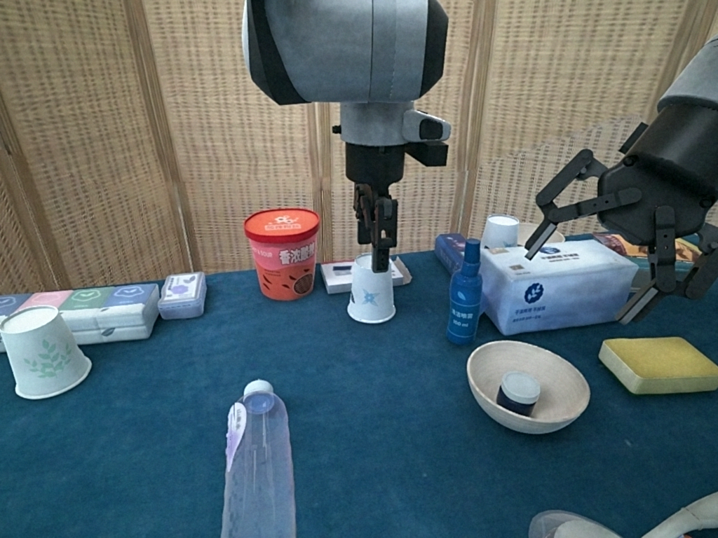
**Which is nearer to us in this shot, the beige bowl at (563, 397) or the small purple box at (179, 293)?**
Comparing how far the beige bowl at (563, 397) and the small purple box at (179, 293) are from the camera, the nearer is the beige bowl.

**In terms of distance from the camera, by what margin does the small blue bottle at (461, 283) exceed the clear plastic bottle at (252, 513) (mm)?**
How much farther the small blue bottle at (461, 283) is than the clear plastic bottle at (252, 513) from the camera: 215 mm.

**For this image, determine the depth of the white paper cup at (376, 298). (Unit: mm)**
The estimated depth of the white paper cup at (376, 298) from the camera is 568 mm.

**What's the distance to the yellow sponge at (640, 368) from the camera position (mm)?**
Measured from the camera, the yellow sponge at (640, 368) is 458 mm away.

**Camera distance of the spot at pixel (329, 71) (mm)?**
The camera depth at the spot at pixel (329, 71) is 334 mm.

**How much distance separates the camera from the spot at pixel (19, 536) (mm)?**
The distance from the camera to the spot at pixel (19, 536) is 321 mm.

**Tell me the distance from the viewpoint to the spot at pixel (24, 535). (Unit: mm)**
The estimated depth of the spot at pixel (24, 535) from the camera is 321 mm.

